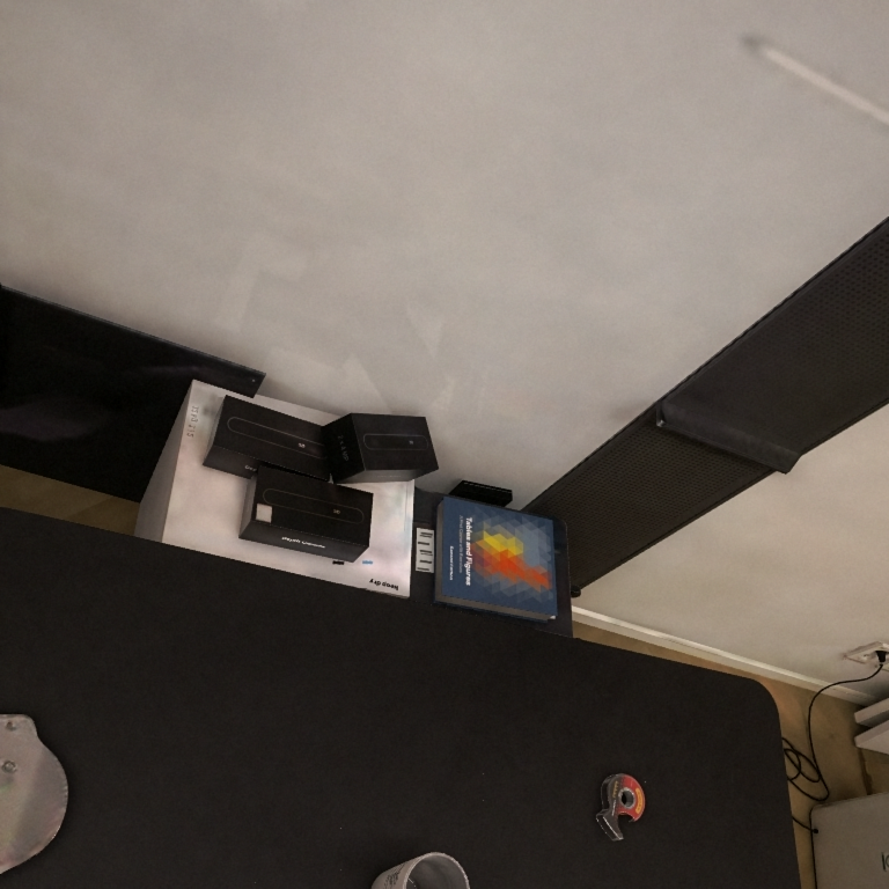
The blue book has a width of 24 centimetres.
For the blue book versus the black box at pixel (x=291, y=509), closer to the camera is the black box.
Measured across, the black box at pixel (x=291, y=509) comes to 12 centimetres.
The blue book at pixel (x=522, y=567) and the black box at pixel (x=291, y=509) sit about 49 centimetres from each other.
